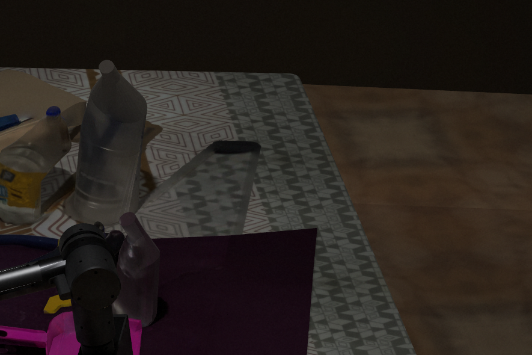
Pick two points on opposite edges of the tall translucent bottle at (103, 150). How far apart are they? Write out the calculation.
Real size ≈ 8.6 cm
Endpoints: (78, 148), (141, 154)
Apparent size = √((141 - 78)² + (154 - 148)²) = 63 px
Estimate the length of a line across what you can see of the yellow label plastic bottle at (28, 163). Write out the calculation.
Real size ≈ 16.8 cm
Endpoints: (3, 219), (56, 105)
Apparent size = √((56 - 3)² + (219 - 105)²) = 126 px
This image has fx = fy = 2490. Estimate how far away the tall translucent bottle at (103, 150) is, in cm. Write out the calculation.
Depth = focal length × real size / apparent size = 2490 × 8.6 / 63 = 339.9 cm
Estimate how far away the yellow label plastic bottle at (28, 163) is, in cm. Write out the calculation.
Depth = focal length × real size / apparent size = 2490 × 16.8 / 126 = 332.0 cm
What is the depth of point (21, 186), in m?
3.297
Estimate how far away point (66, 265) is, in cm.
263.2
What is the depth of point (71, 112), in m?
3.502
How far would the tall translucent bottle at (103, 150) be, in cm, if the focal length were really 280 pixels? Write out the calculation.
Depth = focal length × real size / apparent size = 280 × 8.6 / 63 = 38.2 cm
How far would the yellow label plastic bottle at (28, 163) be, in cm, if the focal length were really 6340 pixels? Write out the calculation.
Depth = focal length × real size / apparent size = 6340 × 16.8 / 126 = 845.3 cm
